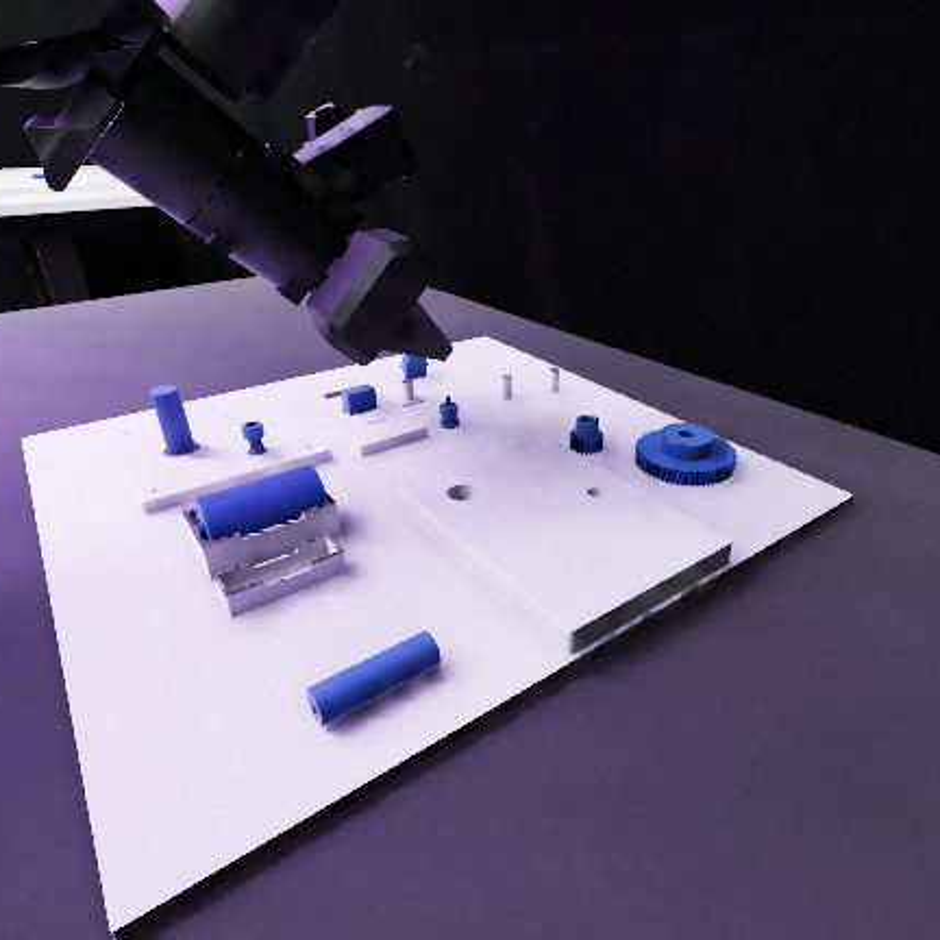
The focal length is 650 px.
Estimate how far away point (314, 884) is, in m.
0.194
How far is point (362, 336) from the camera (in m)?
0.303
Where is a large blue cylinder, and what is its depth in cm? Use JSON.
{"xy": [277, 492], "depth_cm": 32.2}
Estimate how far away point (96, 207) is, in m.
1.555
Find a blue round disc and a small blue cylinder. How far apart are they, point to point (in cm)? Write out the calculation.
Blue round disc: pixel (688, 466), depth ≈ 38.9 cm
Small blue cylinder: pixel (384, 669), depth ≈ 24.3 cm
Gap in the image plane ≈ 16.9 cm
Depth gap = 38.9 − 24.3 = 14.6 cm
Straight-line distance = √(gap in the image plane² + depth gap²) = √(16.9² + 14.6²) = 22.3 cm
